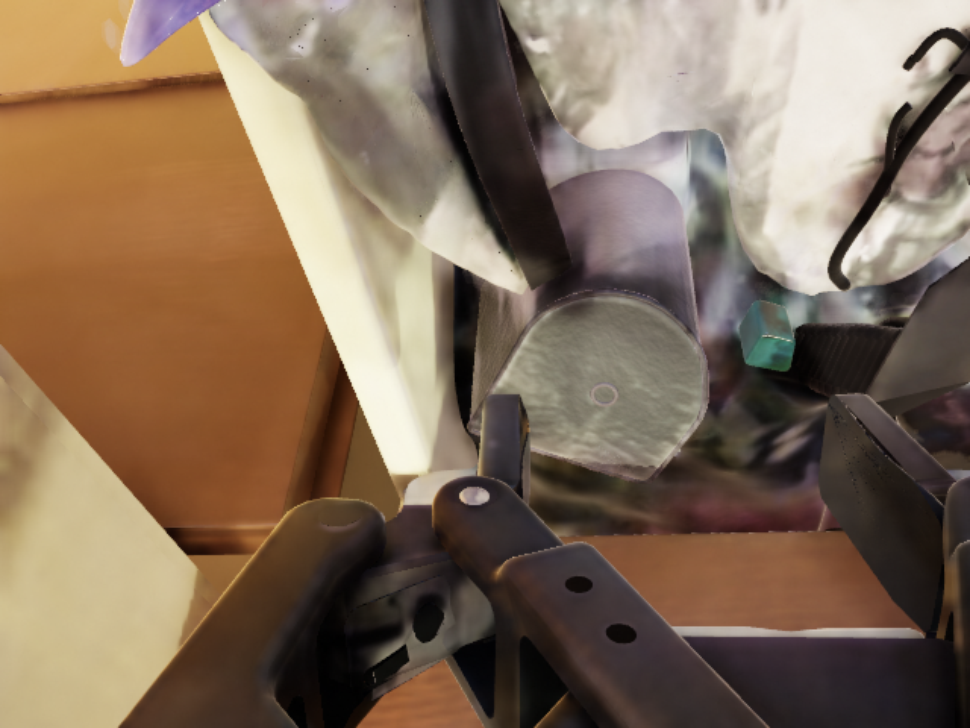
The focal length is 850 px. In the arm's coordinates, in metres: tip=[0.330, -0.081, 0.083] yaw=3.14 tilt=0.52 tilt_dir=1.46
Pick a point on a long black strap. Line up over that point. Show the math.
Long black strap: at (503, 125)
Spot straight below the gripper: (641, 118)
Offset right in the image ≈ -0.034 m
Offset up in the image ≈ 0.042 m
Image right, in the arm's axes = (cos(yaw), sin(yaw)) = (cos(3.14), sin(3.14)) = (-1.000, 0.002)
Image up, in the arm's axes = (-sin(yaw), cos(yaw)) = (-0.002, -1.000)
Move = offset right × image right + offset up × image up = -0.034 × (-1.000, 0.002) + 0.042 × (-0.002, -1.000) = (0.034, -0.042) m
Target = tip + move = (0.330, -0.081) + (0.034, -0.042) = (0.364, -0.123) m
Distance to move = √(0.034² + (-0.042)²) = 0.054 m
Lined up before the move (within 0.02 m)? 0.054 ≥ 0.02, so no
